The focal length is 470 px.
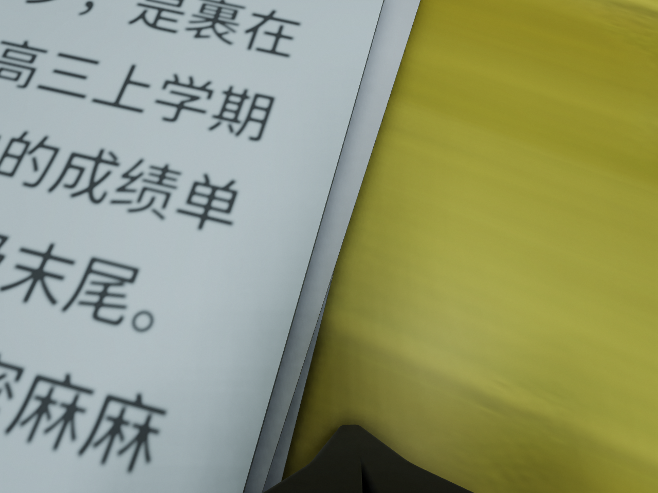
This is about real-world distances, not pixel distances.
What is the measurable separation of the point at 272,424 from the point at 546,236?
0.268 feet

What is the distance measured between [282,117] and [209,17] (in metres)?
0.04

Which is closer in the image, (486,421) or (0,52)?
(486,421)

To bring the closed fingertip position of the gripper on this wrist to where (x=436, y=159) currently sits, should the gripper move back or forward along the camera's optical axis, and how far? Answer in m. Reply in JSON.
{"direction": "forward", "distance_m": 0.028}

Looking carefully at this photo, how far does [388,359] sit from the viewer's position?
110 mm

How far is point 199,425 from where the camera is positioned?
0.10 metres

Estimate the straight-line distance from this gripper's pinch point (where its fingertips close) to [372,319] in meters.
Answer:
0.03

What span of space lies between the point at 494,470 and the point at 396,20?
12.1 centimetres

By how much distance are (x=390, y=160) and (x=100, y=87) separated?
0.264 ft

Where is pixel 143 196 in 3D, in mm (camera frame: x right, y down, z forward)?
(-46, -12, 115)

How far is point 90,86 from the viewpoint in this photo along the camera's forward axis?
0.12m

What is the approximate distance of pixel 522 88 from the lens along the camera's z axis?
137 mm

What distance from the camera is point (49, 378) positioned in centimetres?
10.1

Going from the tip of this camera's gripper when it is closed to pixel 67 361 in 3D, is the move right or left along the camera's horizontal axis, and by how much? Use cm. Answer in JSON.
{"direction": "left", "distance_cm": 6.2}

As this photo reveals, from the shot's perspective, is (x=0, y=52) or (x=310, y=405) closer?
(x=310, y=405)

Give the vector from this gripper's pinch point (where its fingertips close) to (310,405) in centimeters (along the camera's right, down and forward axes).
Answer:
(-0.9, -0.8, 0.6)

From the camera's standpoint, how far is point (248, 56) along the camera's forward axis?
0.420 feet

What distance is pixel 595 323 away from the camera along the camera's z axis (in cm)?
11.3

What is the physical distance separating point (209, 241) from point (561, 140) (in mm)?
99

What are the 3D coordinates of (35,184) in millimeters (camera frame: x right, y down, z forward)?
(-73, -15, 116)

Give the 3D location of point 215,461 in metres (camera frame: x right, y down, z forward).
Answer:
(-0.023, 0.044, 0.095)

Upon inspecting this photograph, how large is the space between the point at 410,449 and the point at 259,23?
11.7 cm

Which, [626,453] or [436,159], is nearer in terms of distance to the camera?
[626,453]

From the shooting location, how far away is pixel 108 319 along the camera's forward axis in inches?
4.14

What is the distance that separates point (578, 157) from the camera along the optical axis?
12.8 centimetres
